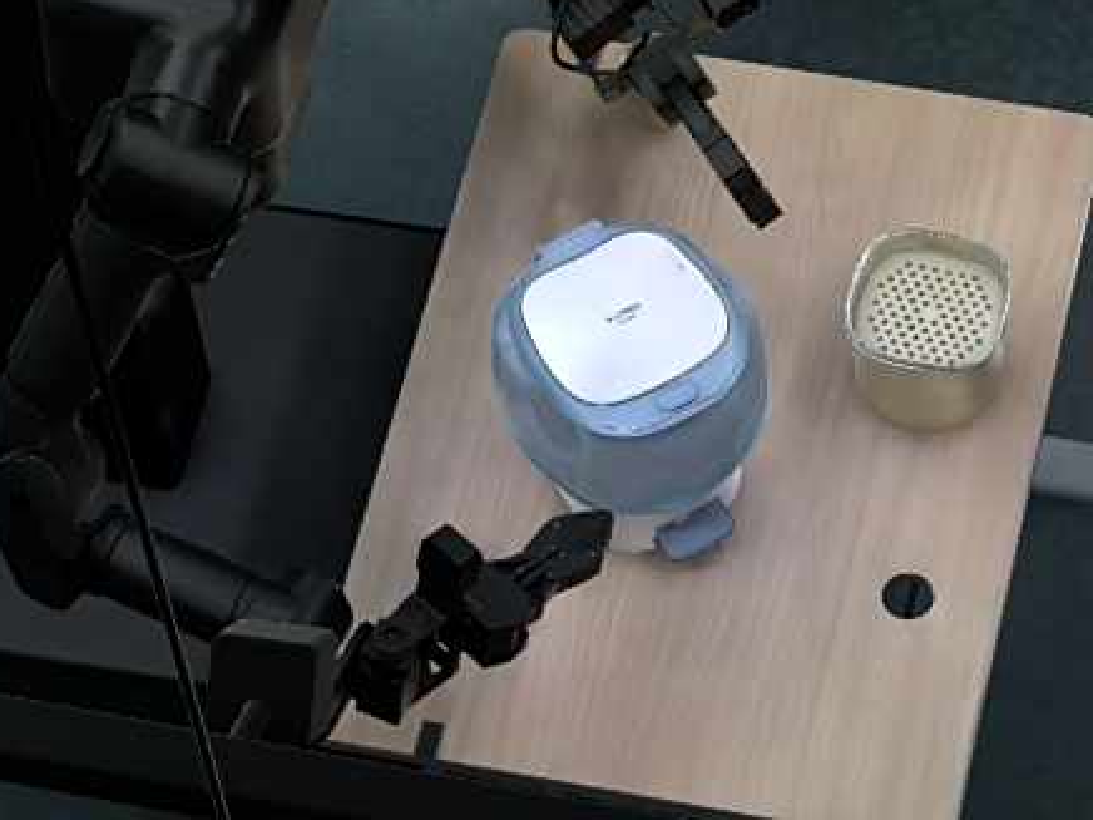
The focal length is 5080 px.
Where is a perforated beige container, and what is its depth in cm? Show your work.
Pixel: (933, 259)
Endpoints: (852, 280), (1004, 318)
Apparent size = √((1004 - 852)² + (318 - 280)²) = 157 px
Real size ≈ 14.3 cm
Distance = focal length · real size / apparent size = 5080 · 14.3 / 157 = 462.7 cm
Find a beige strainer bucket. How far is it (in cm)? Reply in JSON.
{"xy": [943, 412], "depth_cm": 468.3}
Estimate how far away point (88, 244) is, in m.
4.31
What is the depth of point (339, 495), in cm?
514.6
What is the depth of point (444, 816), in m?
2.93
